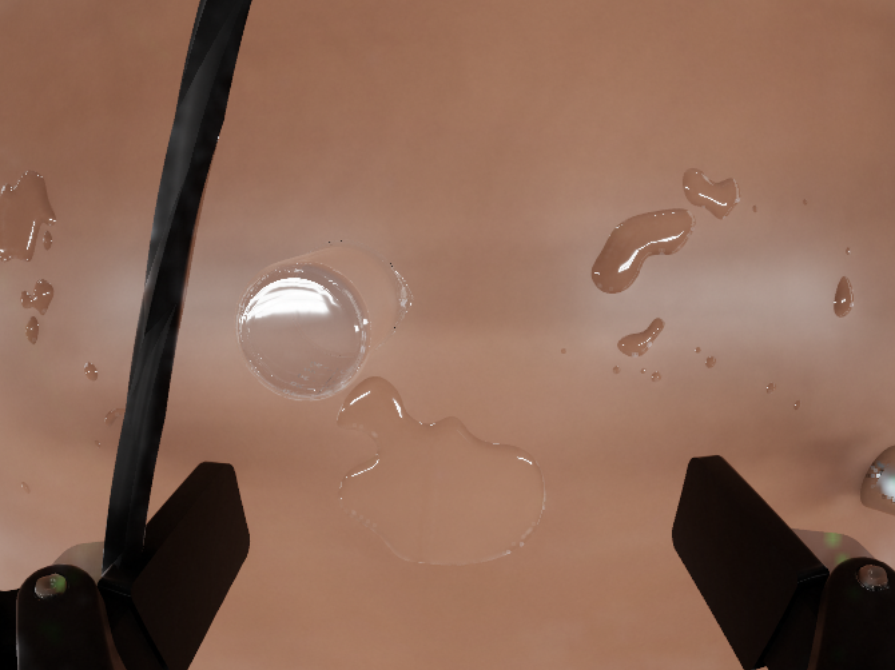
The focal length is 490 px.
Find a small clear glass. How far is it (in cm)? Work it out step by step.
Pixel: (291, 337)
Opposite edges: (268, 266), (366, 364)
Apparent size = √((366 − 268)² + (364 − 266)²) = 139 px
Physical size ≈ 4.0 cm
Distance from the camera = focal length × physical size / apparent size = 490 × 4.0 / 139 = 14.1 cm
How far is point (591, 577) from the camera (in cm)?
21.8
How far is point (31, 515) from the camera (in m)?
0.227
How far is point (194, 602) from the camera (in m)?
0.060
